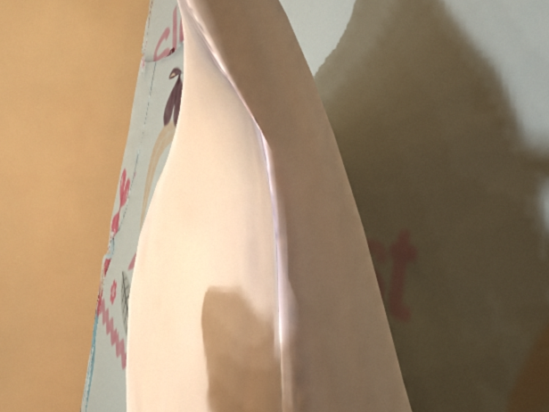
Input: I'm trying to figure out if pixel (83,137) or pixel (405,149) is closer to the camera. Which?
1) pixel (405,149)
2) pixel (83,137)
Output: 1)
Input: I'm trying to figure out if pixel (179,85) or pixel (271,23) is closer to the camera. Which?
1) pixel (271,23)
2) pixel (179,85)
Output: 1)
Input: I'm trying to figure out if pixel (59,85) or pixel (498,370) is closer to the camera. Which?
1) pixel (498,370)
2) pixel (59,85)
Output: 1)
